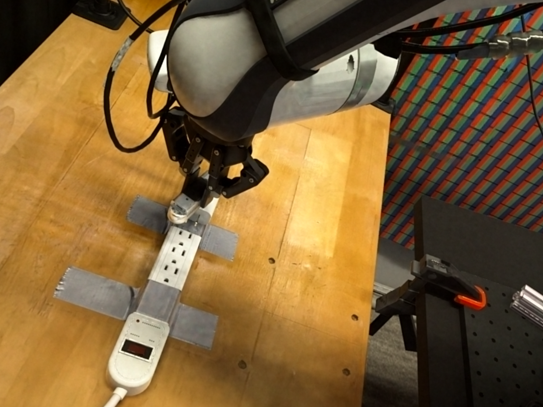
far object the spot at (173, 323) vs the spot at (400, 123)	The spot at (400, 123).
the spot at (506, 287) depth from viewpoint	73 centimetres.
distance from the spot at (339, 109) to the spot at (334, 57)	12 centimetres.
